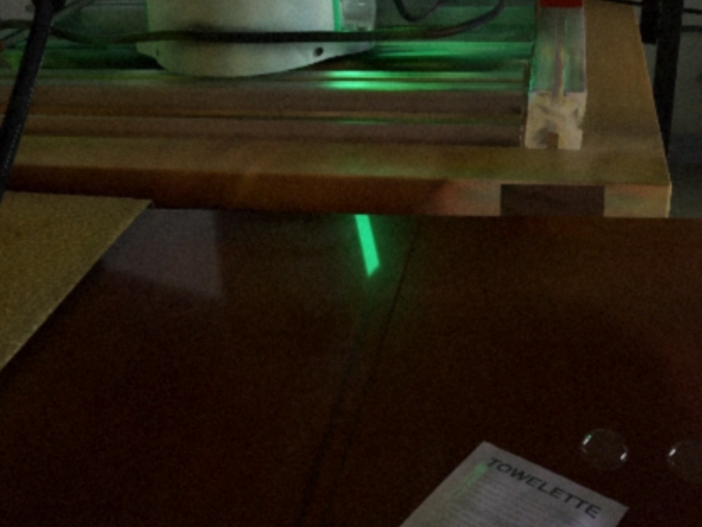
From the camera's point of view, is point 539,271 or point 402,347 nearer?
point 402,347

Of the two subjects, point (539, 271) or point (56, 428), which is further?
point (539, 271)

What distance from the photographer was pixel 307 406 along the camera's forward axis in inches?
15.11

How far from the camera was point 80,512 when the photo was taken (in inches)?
13.57

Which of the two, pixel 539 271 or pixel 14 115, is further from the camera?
pixel 539 271

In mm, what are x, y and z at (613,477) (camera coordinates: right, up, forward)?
(100, -81, 331)

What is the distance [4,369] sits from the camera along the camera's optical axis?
43.0cm

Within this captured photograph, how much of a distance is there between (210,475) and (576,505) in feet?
0.47

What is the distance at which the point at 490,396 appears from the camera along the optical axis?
0.38m

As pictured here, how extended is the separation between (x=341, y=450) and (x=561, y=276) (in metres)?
0.16

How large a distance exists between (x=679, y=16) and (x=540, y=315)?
15.46 inches

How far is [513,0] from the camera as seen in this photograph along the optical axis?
0.74 m

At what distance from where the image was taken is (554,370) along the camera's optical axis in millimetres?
387

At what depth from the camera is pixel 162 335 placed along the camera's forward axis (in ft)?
1.45

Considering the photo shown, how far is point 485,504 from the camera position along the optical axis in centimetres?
32.1

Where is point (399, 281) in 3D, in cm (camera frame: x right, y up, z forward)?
(2.6, -0.9, 46.2)

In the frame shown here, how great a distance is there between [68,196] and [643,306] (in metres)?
0.37
